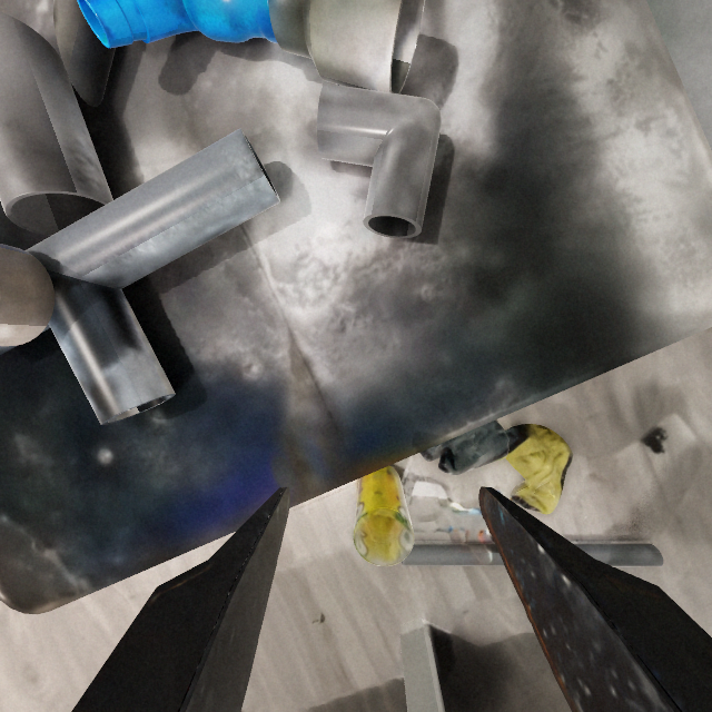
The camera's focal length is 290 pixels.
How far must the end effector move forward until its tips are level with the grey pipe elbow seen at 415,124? 69 mm
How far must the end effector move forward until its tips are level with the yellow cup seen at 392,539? 226 mm
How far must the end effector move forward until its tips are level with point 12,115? 68 mm
